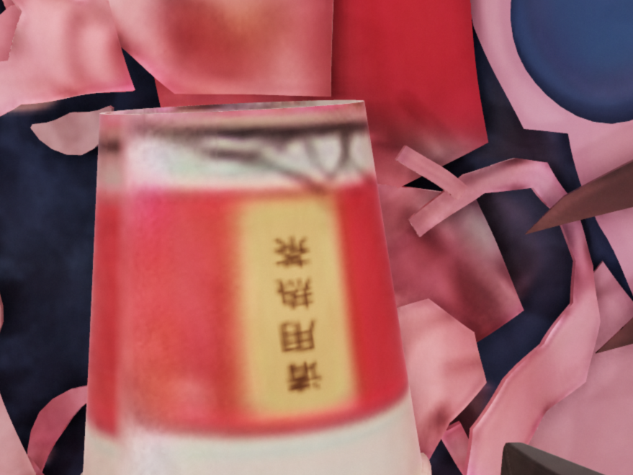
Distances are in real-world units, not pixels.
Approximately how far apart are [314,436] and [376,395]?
0.055ft

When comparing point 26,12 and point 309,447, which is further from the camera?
point 26,12

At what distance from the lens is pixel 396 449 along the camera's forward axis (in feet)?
0.684

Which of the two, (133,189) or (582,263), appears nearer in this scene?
(133,189)

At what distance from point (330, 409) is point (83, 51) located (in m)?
0.095

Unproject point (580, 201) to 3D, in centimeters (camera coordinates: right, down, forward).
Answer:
(6.0, -0.8, 23.9)

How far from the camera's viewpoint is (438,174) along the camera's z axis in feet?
0.770

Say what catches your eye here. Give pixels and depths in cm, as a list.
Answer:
- paper cup [293, 434]: 19.3 cm

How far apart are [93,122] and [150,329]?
0.081 meters

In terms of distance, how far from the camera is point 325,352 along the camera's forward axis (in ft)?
0.642

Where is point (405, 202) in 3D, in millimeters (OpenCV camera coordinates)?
(21, -8, 246)

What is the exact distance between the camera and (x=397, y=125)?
0.795 feet

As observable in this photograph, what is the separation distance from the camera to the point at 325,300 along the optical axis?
19.6 centimetres

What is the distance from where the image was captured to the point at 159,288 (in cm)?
19.2

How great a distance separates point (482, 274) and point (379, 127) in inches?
1.68

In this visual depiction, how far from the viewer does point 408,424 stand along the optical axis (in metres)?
0.215

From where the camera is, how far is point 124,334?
0.197 meters

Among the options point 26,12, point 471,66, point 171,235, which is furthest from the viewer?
point 471,66
